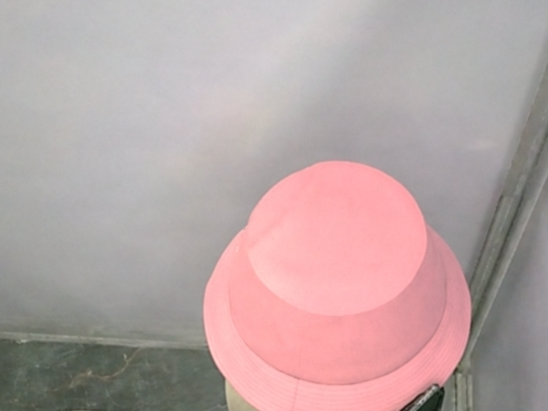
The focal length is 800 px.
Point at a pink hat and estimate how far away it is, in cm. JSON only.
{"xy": [399, 291], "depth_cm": 57.1}
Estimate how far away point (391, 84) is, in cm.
70.4
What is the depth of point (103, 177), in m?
0.857
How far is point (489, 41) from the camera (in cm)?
65.1
